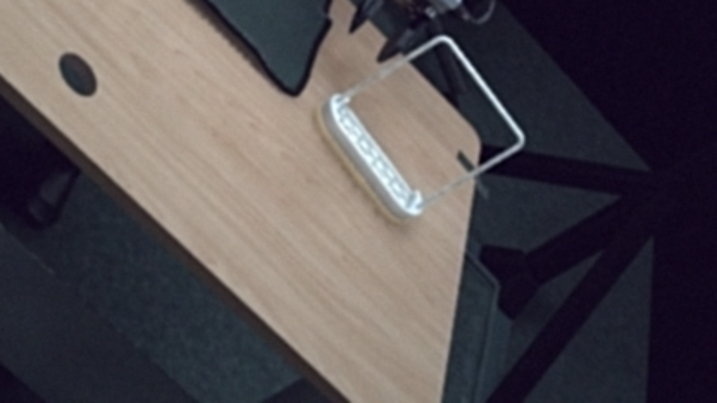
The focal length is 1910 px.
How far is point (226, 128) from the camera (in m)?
2.028
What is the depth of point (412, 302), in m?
2.127
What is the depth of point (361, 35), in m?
2.369
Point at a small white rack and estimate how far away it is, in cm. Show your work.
Position in the image: (350, 131)
Edges: (349, 172), (485, 84)
Size in pixels = √((485 - 349)² + (172 - 84)²) = 162 px
Physical size ≈ 18.8 cm
Distance from the camera = focal length × physical size / size in pixels = 1910 × 18.8 / 162 = 221.7 cm
